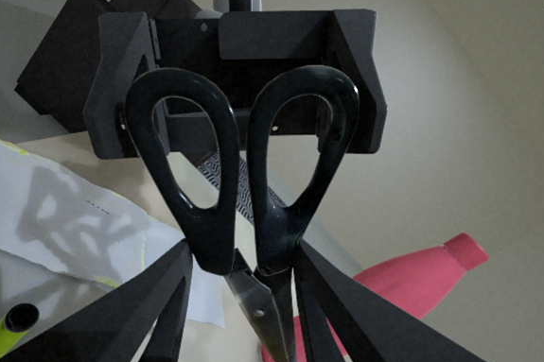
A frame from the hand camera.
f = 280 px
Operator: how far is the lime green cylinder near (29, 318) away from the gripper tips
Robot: About 6.8 inches.
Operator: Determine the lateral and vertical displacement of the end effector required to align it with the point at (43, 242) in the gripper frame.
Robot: Left 7.4 inches and down 3.7 inches.
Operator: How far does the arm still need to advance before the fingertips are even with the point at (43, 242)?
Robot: About 4.8 inches.
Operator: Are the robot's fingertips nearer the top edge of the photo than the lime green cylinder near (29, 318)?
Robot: Yes.
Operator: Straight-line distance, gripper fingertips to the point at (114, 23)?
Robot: About 4.2 inches.
